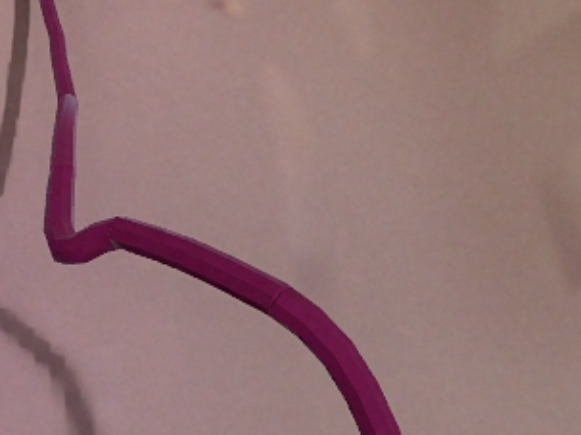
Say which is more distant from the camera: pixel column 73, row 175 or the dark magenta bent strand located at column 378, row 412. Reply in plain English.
Given pixel column 73, row 175 and the dark magenta bent strand located at column 378, row 412, the farther one from the lens is pixel column 73, row 175.
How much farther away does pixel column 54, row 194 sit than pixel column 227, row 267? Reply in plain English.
In this image, pixel column 54, row 194 is behind pixel column 227, row 267 by roughly 2.5cm.
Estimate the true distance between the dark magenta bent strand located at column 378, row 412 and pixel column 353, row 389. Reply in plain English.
A straight line from the dark magenta bent strand located at column 378, row 412 to pixel column 353, row 389 would be 0.4cm long.
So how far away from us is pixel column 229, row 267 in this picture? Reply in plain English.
The distance from the camera to pixel column 229, row 267 is 10.6cm.
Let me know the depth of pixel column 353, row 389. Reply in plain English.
From the viewpoint of this photo, pixel column 353, row 389 is 9.7cm away.
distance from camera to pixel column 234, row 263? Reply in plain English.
Pixel column 234, row 263 has a depth from the camera of 10.6cm.
